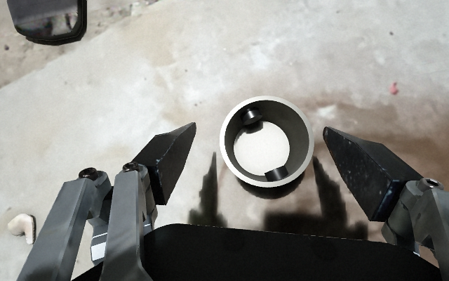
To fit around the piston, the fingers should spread 61 millimetres.
